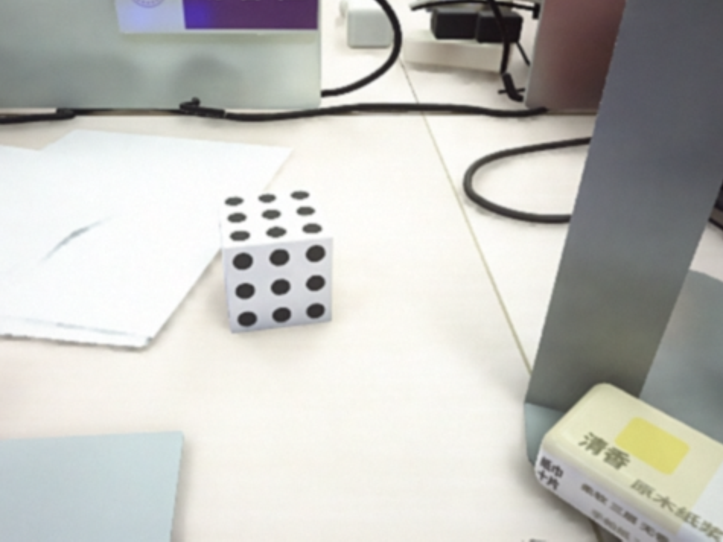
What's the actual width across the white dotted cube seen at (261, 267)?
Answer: It measures about 5.8 centimeters.
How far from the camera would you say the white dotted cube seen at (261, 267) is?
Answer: About 32.3 centimeters from the camera.
